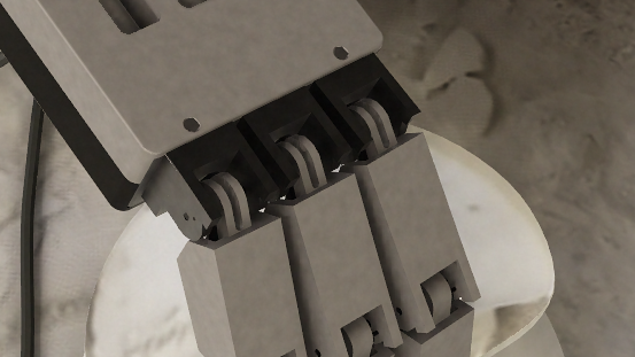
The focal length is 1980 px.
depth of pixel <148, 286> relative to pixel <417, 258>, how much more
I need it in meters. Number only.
0.104
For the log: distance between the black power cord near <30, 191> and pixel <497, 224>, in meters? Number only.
0.309
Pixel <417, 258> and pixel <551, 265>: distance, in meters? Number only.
0.129
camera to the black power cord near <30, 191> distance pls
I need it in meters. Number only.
0.992
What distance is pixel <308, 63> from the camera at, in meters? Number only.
0.636
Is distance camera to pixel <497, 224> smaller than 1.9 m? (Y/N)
Y
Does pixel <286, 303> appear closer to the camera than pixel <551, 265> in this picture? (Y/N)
Y
